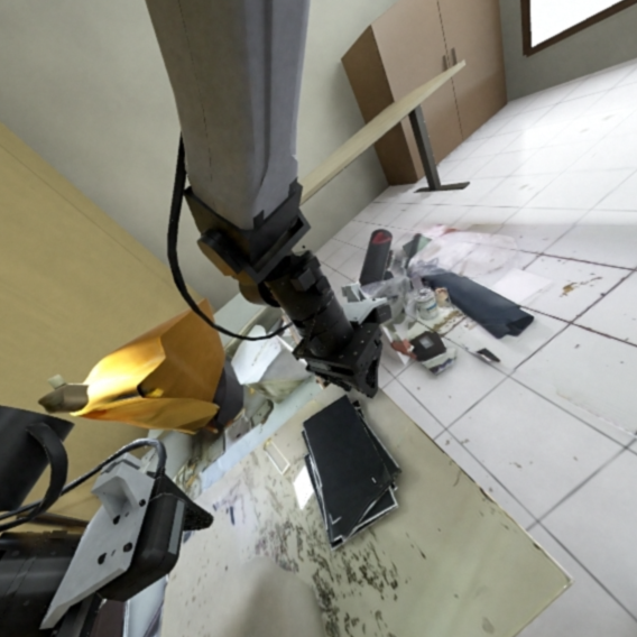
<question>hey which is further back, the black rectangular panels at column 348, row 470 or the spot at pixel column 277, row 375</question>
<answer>the spot at pixel column 277, row 375</answer>
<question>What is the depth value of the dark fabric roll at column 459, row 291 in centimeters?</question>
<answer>121.1 cm</answer>
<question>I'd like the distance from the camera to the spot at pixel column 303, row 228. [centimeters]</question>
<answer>22.2 cm</answer>
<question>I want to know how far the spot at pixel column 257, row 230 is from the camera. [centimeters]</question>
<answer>16.6 cm</answer>
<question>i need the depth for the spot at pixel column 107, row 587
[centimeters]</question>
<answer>12.4 cm</answer>
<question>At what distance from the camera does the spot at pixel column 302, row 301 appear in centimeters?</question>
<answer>22.4 cm</answer>
